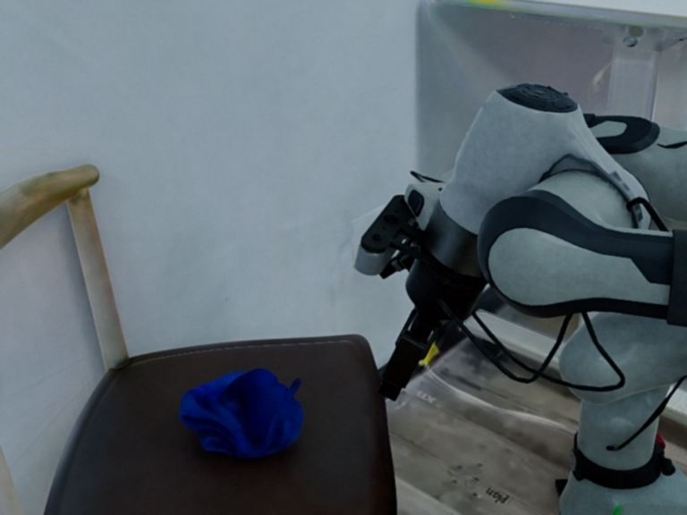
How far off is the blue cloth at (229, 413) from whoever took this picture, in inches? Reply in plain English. The blue cloth at (229, 413) sits 33.6 inches from the camera.
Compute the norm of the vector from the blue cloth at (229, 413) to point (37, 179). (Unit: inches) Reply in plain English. The blue cloth at (229, 413) and point (37, 179) are 12.8 inches apart.
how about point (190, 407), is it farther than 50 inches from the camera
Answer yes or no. no
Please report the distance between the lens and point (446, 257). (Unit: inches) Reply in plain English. The depth of point (446, 257) is 29.7 inches.
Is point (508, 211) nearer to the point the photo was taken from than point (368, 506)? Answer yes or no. yes
